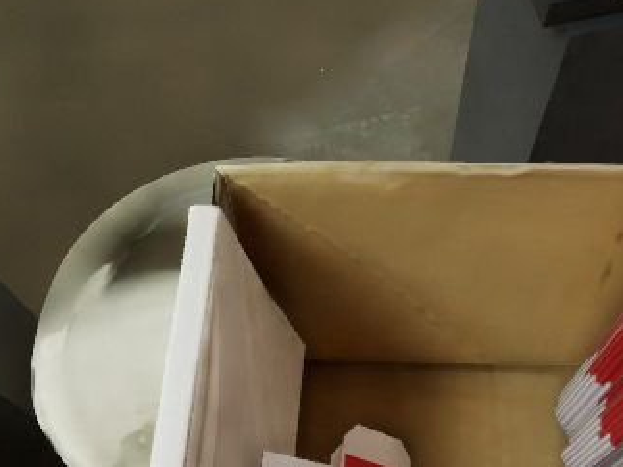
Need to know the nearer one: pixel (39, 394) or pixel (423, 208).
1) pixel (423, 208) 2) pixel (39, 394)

1

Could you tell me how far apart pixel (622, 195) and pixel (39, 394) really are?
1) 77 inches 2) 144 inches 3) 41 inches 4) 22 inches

4

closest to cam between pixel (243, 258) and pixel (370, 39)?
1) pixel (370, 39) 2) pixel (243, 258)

2

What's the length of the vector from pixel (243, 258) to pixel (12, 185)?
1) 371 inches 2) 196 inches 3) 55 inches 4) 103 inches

3

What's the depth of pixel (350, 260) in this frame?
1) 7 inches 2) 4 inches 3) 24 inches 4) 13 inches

4

